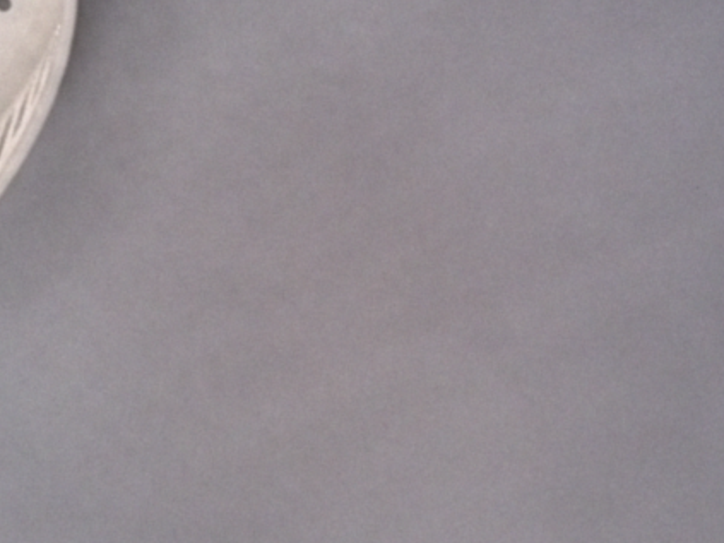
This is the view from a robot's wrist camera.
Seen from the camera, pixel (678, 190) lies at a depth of 14.7 inches.
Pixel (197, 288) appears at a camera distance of 14.2 inches.
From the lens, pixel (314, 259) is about 14.3 inches away.
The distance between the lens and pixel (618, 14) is 13.9 inches.
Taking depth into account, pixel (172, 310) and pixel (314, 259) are 1.7 inches apart.
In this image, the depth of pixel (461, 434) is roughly 15.3 inches.
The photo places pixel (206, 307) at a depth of 14.3 inches.
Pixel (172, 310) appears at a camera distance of 14.2 inches.
